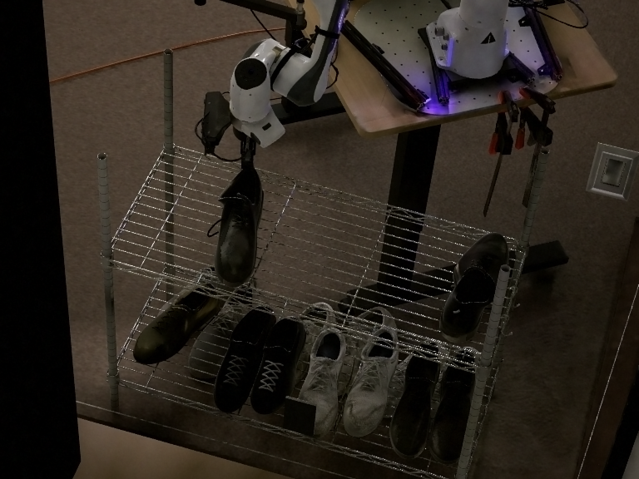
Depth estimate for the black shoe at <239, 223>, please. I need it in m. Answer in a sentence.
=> Looking through the camera, the black shoe at <239, 223> is about 3.6 m away.
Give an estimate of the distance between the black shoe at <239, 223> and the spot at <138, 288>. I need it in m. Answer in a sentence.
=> The spot at <138, 288> lies at a distance from the black shoe at <239, 223> of about 0.8 m.
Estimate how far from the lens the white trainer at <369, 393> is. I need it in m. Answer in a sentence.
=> From the lens, the white trainer at <369, 393> is about 3.8 m away.
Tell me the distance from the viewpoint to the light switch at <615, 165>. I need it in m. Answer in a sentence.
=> Relative to the camera, the light switch at <615, 165> sits at a depth of 2.9 m.
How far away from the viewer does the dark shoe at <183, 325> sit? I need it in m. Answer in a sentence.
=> The distance between the lens and the dark shoe at <183, 325> is 3.9 m.
